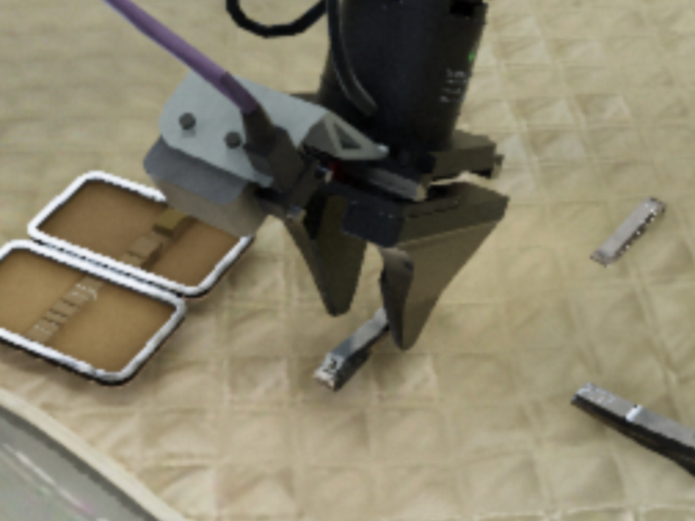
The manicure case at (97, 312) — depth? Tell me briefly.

Its depth is about 557 mm.

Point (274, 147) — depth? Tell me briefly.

Its depth is about 377 mm.

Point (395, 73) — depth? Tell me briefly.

Its depth is about 445 mm.

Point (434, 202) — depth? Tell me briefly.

Its depth is about 447 mm.

